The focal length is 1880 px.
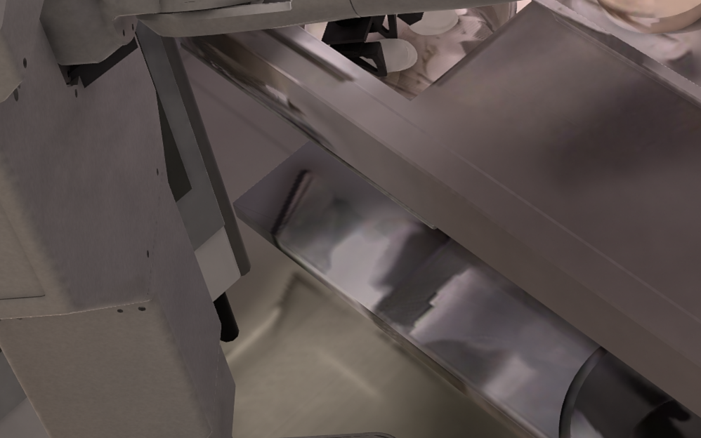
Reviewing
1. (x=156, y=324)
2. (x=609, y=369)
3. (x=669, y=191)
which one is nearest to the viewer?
(x=156, y=324)

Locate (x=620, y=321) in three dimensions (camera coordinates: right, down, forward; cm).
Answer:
(28.5, 10.8, 198.3)

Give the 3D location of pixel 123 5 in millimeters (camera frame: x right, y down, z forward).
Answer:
(-189, -178, 1568)

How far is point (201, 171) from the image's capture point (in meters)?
2.674

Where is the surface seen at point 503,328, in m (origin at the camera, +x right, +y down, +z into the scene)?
(0.227, 0.162, 2.781)

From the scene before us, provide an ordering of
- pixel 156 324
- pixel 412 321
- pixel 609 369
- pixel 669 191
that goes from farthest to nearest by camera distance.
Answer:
pixel 412 321 > pixel 609 369 > pixel 669 191 > pixel 156 324

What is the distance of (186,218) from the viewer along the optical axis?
2.702 metres

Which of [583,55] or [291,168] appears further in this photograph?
[291,168]

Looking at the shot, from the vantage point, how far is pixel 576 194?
2075mm

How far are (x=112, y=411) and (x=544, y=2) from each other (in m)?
0.681

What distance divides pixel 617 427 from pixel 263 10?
123.5 cm

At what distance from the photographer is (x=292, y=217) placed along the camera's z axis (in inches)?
117.17

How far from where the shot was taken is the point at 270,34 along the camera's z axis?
2.296 m

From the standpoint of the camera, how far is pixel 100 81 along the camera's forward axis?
1.731 metres

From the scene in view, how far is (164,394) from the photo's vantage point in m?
2.008

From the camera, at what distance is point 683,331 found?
6.350 ft

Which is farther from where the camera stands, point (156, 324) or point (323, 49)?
point (323, 49)

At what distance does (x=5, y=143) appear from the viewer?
144.6 cm

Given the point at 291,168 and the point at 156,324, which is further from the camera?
the point at 291,168

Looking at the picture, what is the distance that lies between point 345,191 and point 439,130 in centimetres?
83.7

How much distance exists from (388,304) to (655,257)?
0.883m

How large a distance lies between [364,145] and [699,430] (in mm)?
733

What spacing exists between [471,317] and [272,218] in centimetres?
38.3
